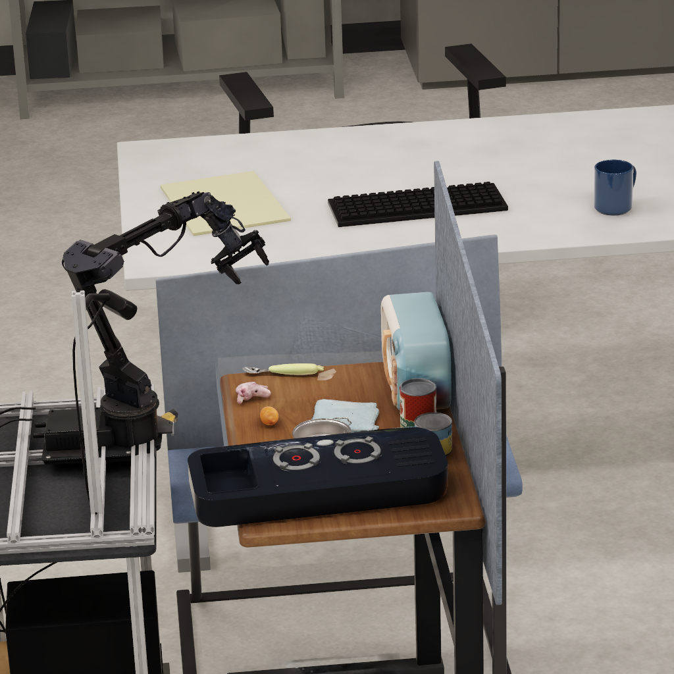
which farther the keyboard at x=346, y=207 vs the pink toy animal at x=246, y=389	the keyboard
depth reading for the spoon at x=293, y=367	4.48 m
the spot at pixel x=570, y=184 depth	5.19 m
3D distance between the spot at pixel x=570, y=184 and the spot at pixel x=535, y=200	0.11 m
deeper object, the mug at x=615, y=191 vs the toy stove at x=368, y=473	the mug
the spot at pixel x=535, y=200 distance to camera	5.12 m
